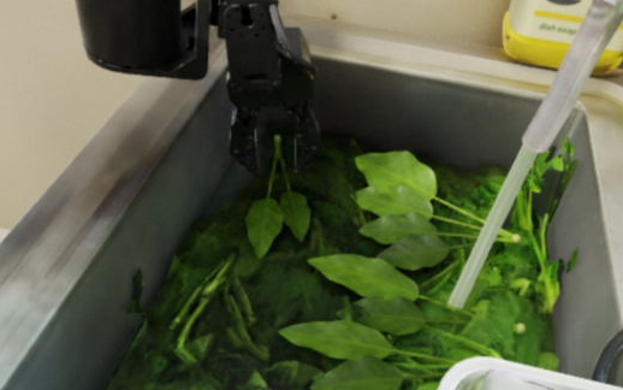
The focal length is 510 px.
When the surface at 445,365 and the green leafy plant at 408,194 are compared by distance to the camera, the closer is the surface at 445,365.
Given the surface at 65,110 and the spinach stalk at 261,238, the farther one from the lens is the surface at 65,110.
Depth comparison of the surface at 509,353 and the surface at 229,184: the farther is the surface at 229,184.
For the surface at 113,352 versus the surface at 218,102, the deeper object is the surface at 218,102.
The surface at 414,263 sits 0.54 m from the camera.
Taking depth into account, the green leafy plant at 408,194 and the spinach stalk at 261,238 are 0.18 m apart.
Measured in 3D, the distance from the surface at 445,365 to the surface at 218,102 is 0.37 m.
